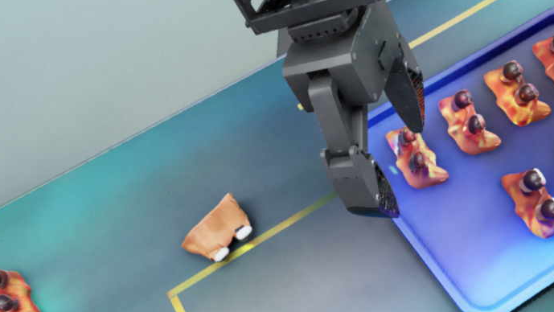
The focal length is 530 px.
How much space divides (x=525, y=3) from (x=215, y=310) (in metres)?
0.522

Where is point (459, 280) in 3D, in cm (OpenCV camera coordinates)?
(17.9, 12.2, 51.7)

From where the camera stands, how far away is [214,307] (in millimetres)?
547

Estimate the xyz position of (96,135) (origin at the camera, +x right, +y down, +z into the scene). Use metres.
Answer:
(-0.544, -0.062, 1.615)

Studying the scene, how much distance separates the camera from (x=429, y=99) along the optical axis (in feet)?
2.017

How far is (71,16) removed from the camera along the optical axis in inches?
73.44

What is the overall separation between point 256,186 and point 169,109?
107.2 cm

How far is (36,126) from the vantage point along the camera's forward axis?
1.667 m

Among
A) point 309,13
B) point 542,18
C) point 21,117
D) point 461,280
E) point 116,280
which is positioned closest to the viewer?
point 309,13

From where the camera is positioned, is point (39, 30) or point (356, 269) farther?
point (39, 30)

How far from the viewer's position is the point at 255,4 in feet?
5.761

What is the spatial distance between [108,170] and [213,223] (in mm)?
170

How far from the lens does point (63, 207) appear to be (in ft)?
2.068

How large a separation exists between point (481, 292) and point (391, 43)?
272mm

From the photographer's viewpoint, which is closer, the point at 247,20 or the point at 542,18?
the point at 247,20

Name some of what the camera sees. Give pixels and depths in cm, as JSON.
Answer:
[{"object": "orange flared toy", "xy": [211, 244], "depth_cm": 55.3}, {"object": "orange wavy toy", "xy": [8, 283], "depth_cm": 57.4}]

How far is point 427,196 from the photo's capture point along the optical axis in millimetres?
561

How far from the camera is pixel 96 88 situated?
1.698 metres
